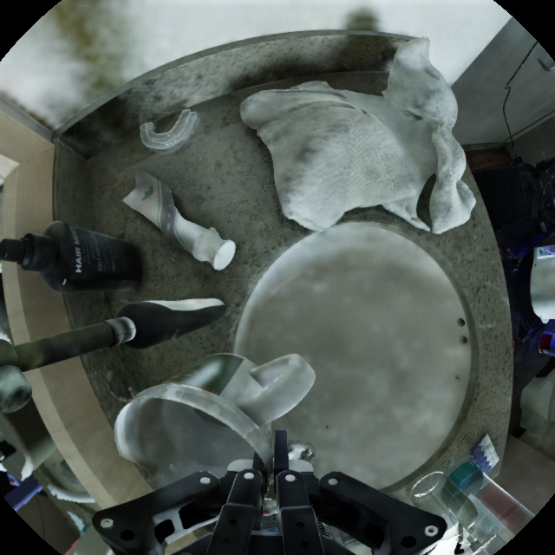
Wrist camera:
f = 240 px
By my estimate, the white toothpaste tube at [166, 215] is 0.24 metres from the camera.
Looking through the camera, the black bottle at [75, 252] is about 0.14 metres away.
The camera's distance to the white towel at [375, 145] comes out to 0.20 metres.
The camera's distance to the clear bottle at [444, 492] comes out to 0.20 metres.
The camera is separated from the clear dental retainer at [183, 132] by 0.25 metres.
